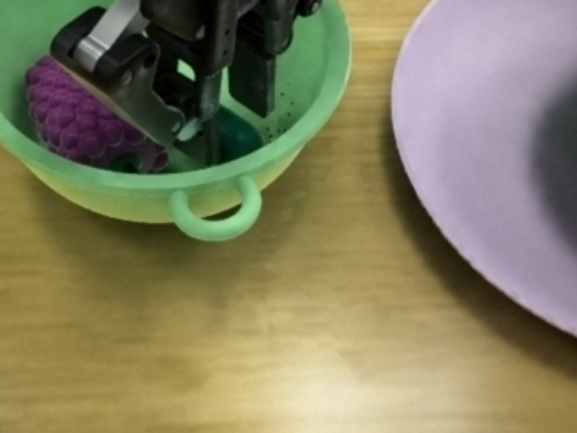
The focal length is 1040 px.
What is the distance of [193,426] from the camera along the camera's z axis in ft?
1.258

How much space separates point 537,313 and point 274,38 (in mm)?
146

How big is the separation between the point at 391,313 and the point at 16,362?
0.147m

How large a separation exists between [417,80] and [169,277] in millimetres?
148

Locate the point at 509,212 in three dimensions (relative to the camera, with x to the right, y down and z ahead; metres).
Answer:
(0.095, -0.002, 0.446)

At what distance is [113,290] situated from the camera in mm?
416

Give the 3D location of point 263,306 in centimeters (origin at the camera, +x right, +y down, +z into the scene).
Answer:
(-1.0, 3.6, 41.5)

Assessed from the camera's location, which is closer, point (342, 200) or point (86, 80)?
point (86, 80)

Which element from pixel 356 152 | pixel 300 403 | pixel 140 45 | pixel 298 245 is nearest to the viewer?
pixel 140 45

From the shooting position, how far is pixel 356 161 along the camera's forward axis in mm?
461

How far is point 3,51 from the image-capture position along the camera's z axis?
0.442 metres

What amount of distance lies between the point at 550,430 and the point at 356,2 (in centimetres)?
23.7

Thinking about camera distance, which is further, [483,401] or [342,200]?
[342,200]

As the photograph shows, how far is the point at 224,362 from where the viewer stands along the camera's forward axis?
399 mm

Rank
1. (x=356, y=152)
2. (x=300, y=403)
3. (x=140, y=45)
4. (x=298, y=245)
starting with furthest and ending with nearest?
(x=356, y=152) → (x=298, y=245) → (x=300, y=403) → (x=140, y=45)

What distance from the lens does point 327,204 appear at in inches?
17.57

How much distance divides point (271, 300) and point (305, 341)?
2.3cm

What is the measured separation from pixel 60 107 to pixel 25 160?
0.043 metres

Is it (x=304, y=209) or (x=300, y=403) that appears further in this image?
(x=304, y=209)

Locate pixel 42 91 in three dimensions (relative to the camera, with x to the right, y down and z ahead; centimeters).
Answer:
(-10.1, -5.1, 42.6)

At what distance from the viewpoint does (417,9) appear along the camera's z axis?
1.708ft

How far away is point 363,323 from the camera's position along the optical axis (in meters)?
0.413

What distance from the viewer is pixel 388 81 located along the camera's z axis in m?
0.491
